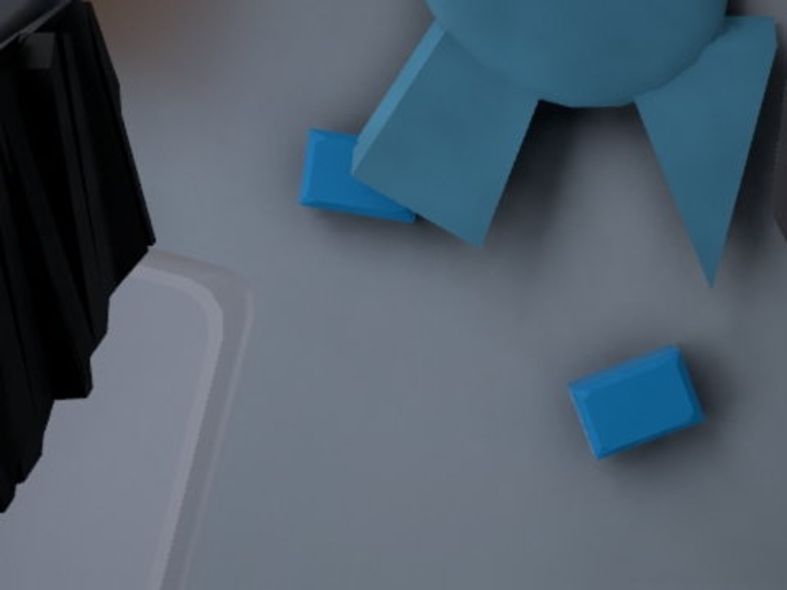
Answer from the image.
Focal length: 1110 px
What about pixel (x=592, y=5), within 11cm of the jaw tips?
Yes.
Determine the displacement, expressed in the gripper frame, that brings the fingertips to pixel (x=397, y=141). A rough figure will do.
Left: 1cm, then down: 2cm, then forward: 4cm.
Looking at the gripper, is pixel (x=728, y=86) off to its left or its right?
Right.
